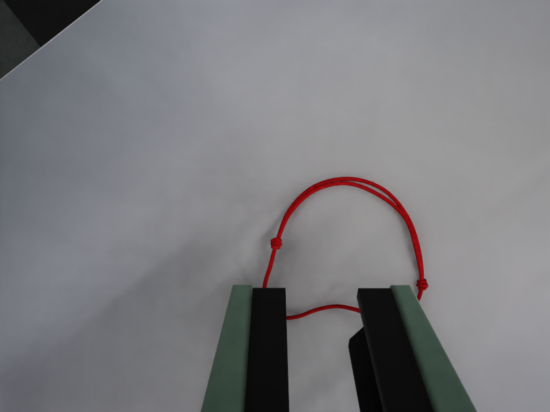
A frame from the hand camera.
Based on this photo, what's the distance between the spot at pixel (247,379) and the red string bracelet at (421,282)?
83 millimetres
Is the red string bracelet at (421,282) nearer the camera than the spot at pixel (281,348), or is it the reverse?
The spot at pixel (281,348)
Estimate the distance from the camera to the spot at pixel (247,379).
69 millimetres
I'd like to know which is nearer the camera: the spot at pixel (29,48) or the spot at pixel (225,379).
The spot at pixel (225,379)
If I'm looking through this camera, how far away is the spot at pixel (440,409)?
64 millimetres
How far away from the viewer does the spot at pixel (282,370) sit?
70 millimetres
